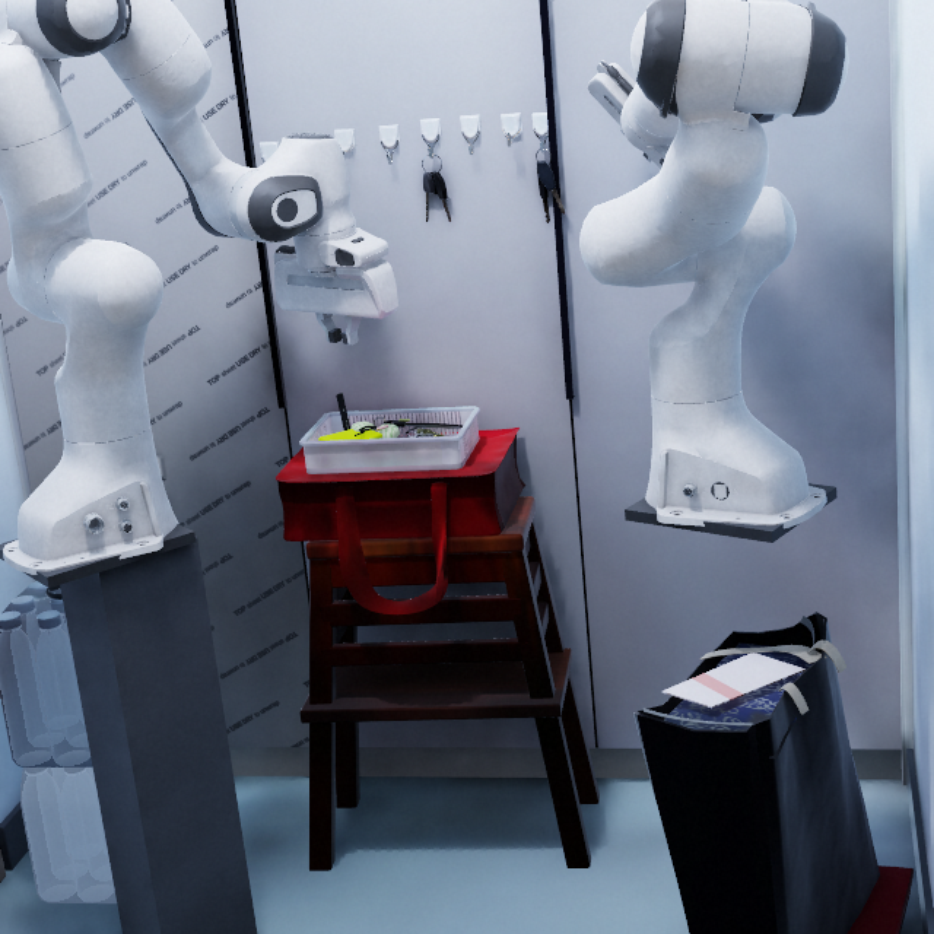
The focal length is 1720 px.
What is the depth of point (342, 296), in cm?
237.2
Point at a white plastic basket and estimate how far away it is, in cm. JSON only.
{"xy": [400, 447], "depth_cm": 239.8}
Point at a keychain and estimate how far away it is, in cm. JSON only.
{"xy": [362, 426], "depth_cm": 249.0}
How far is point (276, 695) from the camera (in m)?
2.777
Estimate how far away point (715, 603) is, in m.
2.587
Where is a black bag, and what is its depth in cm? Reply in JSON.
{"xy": [803, 858], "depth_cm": 200.1}
